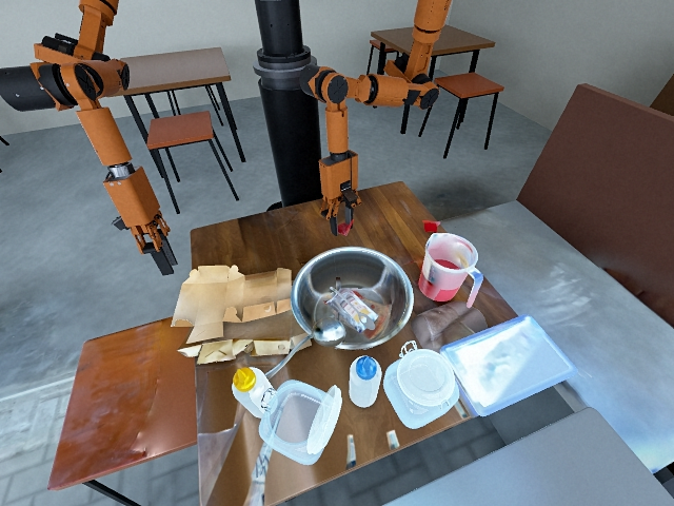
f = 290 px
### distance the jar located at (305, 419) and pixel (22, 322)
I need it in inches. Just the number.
67.0

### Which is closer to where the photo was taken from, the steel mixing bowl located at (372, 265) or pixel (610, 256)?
steel mixing bowl located at (372, 265)

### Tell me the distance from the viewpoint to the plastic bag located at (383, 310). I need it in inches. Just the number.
27.3

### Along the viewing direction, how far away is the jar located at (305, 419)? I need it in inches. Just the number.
21.8

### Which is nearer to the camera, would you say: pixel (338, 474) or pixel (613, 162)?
pixel (338, 474)

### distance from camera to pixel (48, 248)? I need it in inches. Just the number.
69.1

